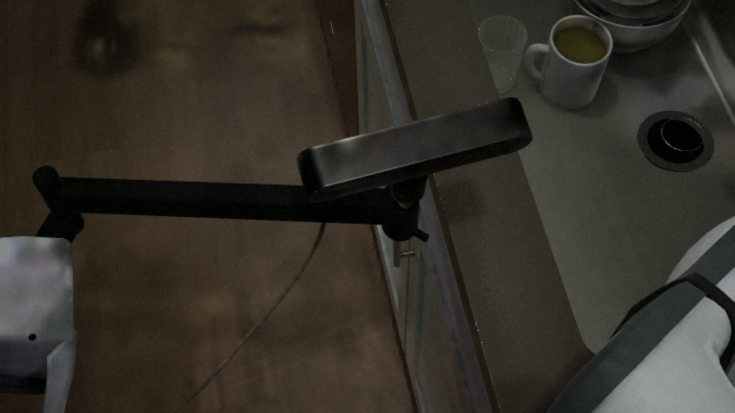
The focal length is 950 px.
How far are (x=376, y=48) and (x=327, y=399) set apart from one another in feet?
2.515

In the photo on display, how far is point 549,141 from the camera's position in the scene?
132.6 centimetres

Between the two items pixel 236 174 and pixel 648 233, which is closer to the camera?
pixel 648 233

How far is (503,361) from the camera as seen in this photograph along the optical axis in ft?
3.028

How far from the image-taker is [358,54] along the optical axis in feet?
5.361

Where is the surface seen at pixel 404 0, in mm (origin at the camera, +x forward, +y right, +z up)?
(1171, 45, 255)

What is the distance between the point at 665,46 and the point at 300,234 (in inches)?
36.22

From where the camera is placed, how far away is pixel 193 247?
2.040 m

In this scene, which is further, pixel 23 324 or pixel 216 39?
pixel 216 39

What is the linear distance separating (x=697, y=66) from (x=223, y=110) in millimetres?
1174

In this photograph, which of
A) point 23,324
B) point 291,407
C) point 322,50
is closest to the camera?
point 23,324

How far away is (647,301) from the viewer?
42.4 cm

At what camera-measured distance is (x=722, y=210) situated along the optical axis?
1.264 m

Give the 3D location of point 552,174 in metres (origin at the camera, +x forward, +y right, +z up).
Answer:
(1.297, 0.253, 0.044)

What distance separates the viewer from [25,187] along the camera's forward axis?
2.124m

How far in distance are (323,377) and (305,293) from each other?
0.188 m

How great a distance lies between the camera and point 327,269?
200.8 cm
